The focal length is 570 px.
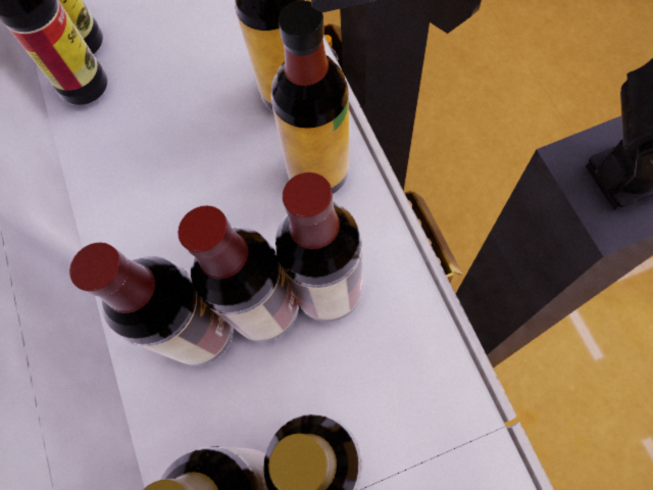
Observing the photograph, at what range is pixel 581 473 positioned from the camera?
61.82 inches

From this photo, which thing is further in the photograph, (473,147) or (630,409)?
(473,147)

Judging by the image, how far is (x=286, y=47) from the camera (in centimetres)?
43.6

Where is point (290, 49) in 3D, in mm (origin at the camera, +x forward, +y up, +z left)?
(432, 148, 27)

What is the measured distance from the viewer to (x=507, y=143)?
76.58 inches

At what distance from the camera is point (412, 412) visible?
54.9cm

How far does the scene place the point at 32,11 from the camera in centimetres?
55.7

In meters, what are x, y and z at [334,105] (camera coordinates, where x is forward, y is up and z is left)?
(0.486, 0.119, -0.007)

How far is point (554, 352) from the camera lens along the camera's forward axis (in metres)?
1.689

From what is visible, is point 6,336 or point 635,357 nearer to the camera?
point 6,336

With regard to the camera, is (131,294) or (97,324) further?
(97,324)

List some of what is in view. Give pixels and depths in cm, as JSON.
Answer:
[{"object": "soy bottle", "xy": [64, 42], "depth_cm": 60.9}, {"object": "brown label bottle", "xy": [325, 290], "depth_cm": 46.4}, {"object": "amber label bottle", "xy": [295, 109], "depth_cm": 48.1}]

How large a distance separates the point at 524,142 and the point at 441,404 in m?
1.586

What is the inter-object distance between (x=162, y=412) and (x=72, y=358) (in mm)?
112

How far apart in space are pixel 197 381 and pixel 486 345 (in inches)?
28.19

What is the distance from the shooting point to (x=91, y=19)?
2.280 feet

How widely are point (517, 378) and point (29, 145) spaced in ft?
4.824

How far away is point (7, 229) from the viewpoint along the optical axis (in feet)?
1.537
